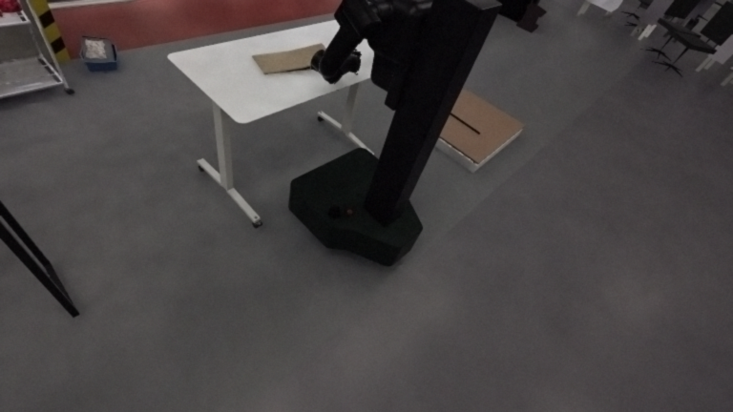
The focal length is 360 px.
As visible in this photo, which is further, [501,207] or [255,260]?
[501,207]

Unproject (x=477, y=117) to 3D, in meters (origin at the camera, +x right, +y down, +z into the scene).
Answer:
(1.015, -0.806, 3.293)

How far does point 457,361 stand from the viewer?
186.6cm

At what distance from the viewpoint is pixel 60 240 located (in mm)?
1822

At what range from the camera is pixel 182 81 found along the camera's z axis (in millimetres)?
2862

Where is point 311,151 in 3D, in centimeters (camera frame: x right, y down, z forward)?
(-40.5, -40.5, 266.4)

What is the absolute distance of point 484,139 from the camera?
3.081 meters

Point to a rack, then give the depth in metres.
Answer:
[8, 21], 2.123 metres

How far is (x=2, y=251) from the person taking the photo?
172.8cm

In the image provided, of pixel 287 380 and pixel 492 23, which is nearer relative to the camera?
pixel 492 23

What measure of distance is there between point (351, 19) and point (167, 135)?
1795 millimetres

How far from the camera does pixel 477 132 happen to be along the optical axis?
10.203ft

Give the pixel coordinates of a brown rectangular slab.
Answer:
[470, 105]

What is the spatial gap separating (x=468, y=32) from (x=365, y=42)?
4.027 ft

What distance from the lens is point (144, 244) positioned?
190.7 centimetres

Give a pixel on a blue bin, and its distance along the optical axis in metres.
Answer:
[99,58], 2.712 metres

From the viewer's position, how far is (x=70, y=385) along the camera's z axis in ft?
4.757

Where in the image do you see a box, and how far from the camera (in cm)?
[455,155], 294.3 cm

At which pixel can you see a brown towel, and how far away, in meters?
(300, 62), 1.862 meters

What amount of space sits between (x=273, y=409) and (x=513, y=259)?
5.600 ft

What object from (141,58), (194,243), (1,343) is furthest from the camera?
(141,58)

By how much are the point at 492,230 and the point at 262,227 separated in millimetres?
1559
